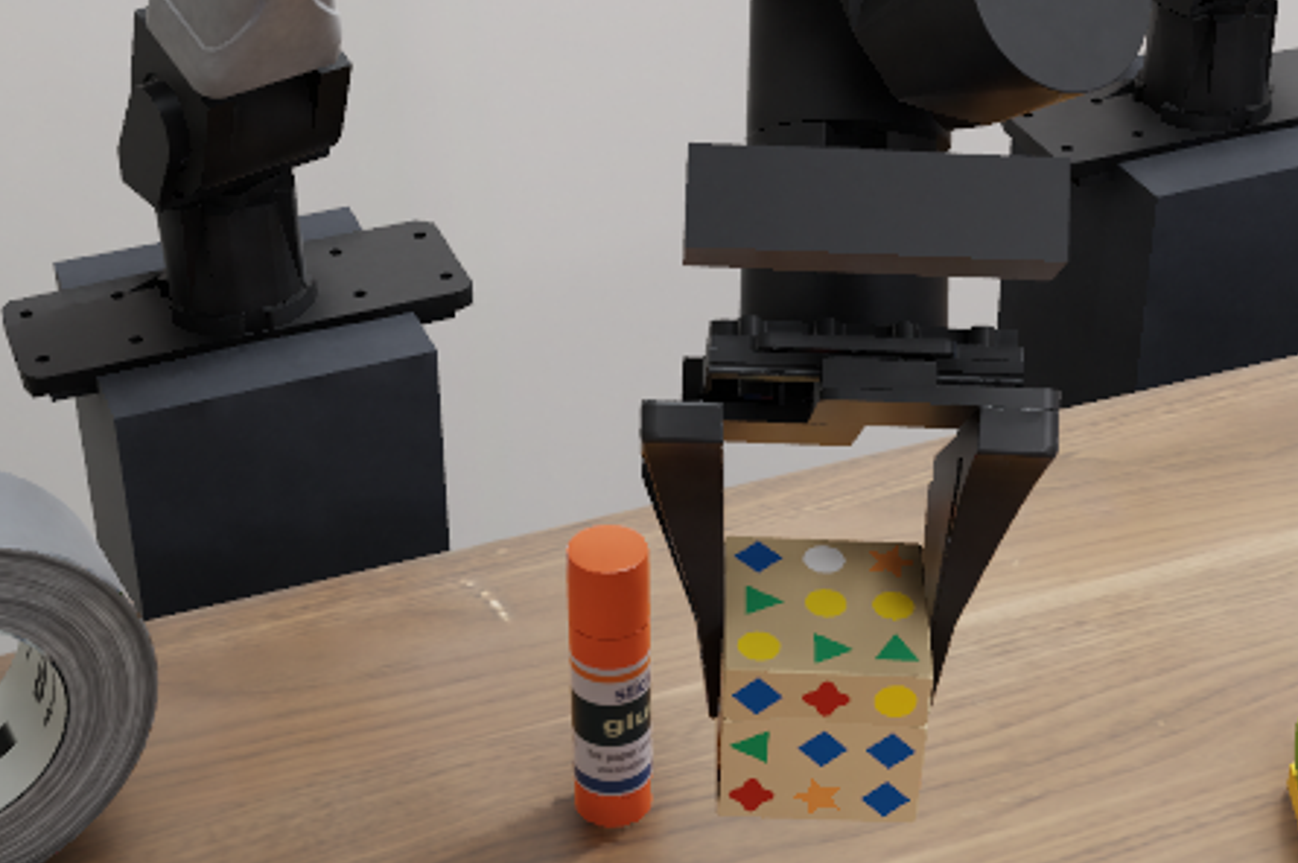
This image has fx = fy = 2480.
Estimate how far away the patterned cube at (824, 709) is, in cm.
69.3
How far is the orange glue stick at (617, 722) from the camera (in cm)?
79.5
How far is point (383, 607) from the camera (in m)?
0.918
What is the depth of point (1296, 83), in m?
1.280
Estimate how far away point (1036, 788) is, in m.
0.833
